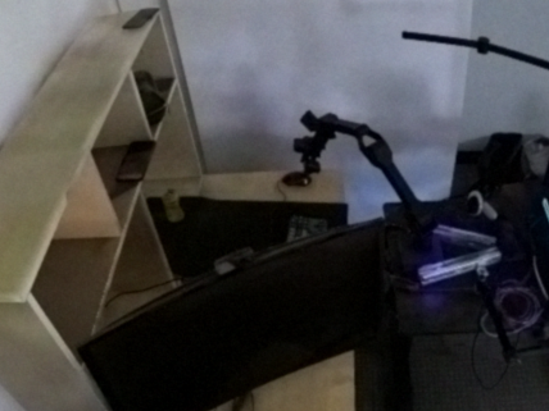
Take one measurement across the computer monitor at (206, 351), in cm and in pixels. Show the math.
True span ≈ 73.3 cm
Opposite edges: (110, 407), (384, 249)
Span in the image = √((384 − 110)² + (407 − 249)²) = 316 px
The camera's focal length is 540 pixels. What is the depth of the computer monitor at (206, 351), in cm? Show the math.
Depth = focal length × true span / span in the image = 540 × 73.3 / 316 = 125.3 cm
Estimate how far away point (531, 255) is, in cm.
164.8
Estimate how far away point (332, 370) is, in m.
1.539
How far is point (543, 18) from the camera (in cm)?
226.0
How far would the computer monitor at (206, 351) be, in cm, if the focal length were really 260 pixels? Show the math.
Depth = focal length × true span / span in the image = 260 × 73.3 / 316 = 60.3 cm
